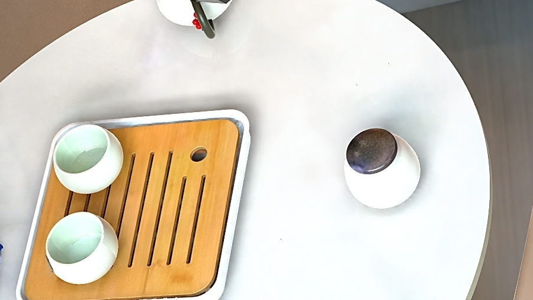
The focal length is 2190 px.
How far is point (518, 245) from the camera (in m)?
2.780
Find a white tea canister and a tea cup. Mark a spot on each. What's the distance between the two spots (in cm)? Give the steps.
White tea canister: at (369, 187), depth ~ 192.0 cm
Tea cup: at (80, 148), depth ~ 207.5 cm
Difference in the image plane ~ 26.6 cm
Depth difference = 207.5 - 192.0 = 15.5 cm
Straight-line distance = sqrt(difference in the image plane**2 + depth difference**2) = sqrt(26.6**2 + 15.5**2) = 30.8 cm
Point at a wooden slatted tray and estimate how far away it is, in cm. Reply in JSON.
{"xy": [188, 139], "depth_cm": 205.2}
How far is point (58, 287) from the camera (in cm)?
199.7
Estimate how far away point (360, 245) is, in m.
1.938
